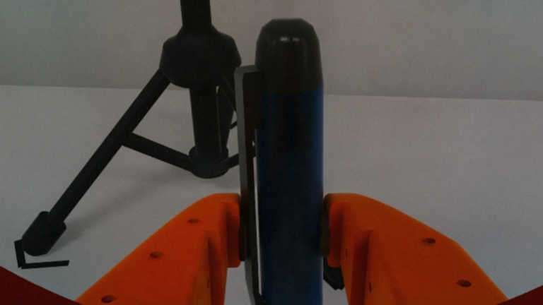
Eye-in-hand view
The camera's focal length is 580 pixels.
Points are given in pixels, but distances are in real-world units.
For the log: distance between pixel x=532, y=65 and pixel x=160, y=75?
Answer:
11.1in
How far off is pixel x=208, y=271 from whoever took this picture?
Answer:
3.1in
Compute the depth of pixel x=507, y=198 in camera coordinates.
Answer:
13.4in
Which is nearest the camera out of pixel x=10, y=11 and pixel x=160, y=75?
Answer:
Pixel x=160, y=75
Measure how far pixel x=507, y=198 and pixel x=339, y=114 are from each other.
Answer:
5.3in
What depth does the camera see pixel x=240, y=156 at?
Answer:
3.5in
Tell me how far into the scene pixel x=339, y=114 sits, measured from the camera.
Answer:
16.8in
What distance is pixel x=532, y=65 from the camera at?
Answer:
16.7in
